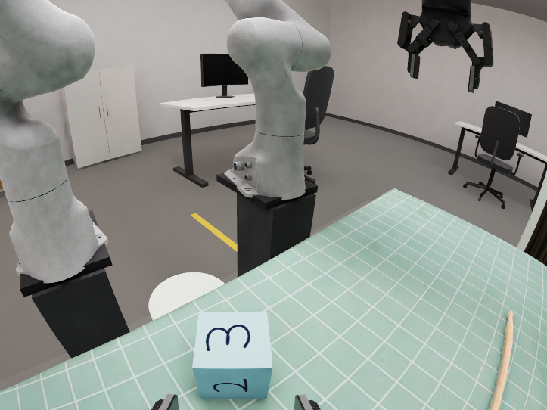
**Is the wooden stick sitting left or right of the fingertips?
A: right
B: left**
A

**Quick one: lateral offset from the jaws to the blue numbered cube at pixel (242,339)?**
0.005 m to the right.

**how far is the spot at pixel (90,297) away from the gripper tips
A: 0.616 m
B: 1.845 m
C: 1.066 m
D: 0.356 m**
D

**lateral offset of the spot at pixel (8,124) from the gripper fingers?
A: 0.313 m to the right
B: 0.313 m to the left**
B

**How far should you strafe to line up with the spot at pixel (102,349)?
A: 0.167 m to the right
B: 0.167 m to the left**
B

**What's the range from the camera to the wooden stick?
A: 0.409 m
B: 0.239 m
C: 0.081 m
D: 0.139 m**
B

